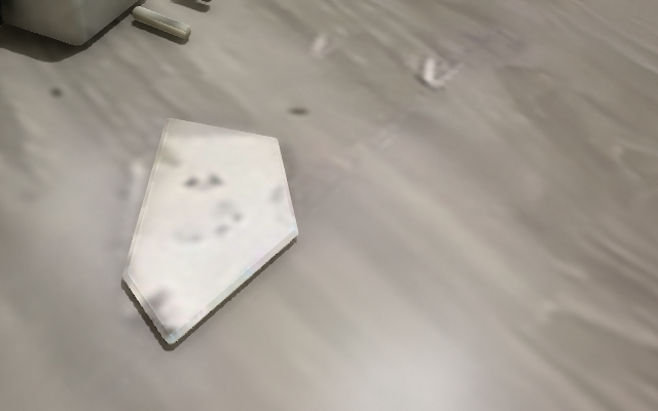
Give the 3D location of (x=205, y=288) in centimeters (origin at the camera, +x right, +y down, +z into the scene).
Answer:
(-3.0, 2.0, 16.0)

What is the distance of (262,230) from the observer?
0.566ft

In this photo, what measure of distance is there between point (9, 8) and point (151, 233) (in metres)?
0.095

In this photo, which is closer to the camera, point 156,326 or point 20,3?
point 156,326

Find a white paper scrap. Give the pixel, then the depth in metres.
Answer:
(236, 213), 0.175 metres

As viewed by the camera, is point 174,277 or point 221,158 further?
point 221,158

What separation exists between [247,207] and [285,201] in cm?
1.0

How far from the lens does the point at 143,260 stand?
0.163 m

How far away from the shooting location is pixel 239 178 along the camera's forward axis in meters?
0.183

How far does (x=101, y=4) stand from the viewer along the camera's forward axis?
21.1cm

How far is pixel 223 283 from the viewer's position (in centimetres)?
16.1

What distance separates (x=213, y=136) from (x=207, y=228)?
0.033 m

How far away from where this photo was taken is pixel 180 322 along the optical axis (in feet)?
0.504

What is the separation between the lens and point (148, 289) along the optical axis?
158mm

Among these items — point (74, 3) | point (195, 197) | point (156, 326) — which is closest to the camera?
point (156, 326)

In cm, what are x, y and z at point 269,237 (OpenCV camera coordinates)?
(-1.5, 0.8, 17.1)

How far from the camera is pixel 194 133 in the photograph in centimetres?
19.1

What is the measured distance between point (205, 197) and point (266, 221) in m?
0.018
